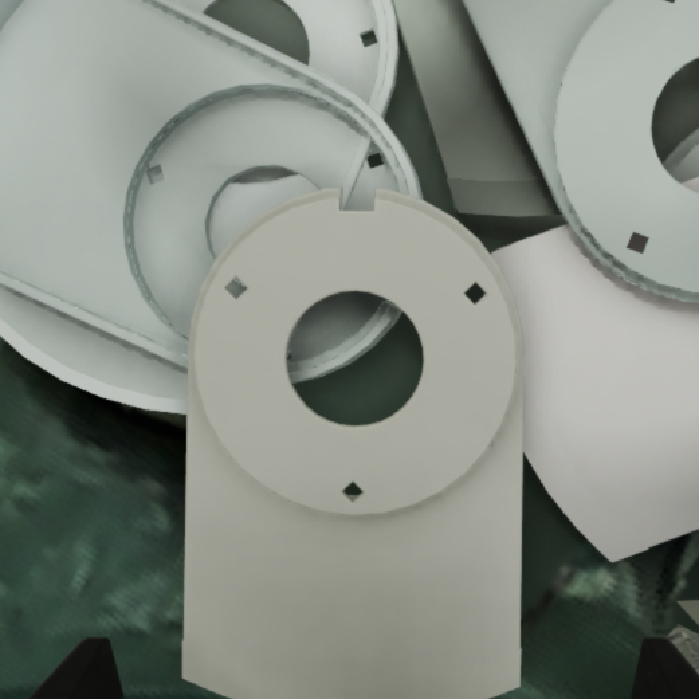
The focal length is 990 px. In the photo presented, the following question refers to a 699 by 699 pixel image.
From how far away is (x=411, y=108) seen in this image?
0.178m

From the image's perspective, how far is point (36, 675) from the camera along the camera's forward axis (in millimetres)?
186

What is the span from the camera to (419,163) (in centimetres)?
17.8

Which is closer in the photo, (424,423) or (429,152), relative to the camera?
(424,423)

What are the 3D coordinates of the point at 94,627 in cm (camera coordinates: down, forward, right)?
(5.1, 18.5, -4.7)

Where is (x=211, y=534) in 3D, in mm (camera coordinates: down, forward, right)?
(31, 165, -23)

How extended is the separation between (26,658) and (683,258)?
0.445 feet

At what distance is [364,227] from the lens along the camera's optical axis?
153mm

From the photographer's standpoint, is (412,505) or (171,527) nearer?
(412,505)

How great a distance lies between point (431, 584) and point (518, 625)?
1.6cm

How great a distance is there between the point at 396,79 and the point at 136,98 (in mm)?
45

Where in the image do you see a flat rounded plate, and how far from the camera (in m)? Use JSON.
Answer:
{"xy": [444, 557], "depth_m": 0.164}

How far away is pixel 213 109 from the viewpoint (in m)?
0.173

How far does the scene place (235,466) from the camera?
0.163m

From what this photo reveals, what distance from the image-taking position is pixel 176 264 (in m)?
0.175

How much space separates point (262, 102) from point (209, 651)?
0.308 feet

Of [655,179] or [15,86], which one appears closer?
[655,179]

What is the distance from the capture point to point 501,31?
15.5 centimetres
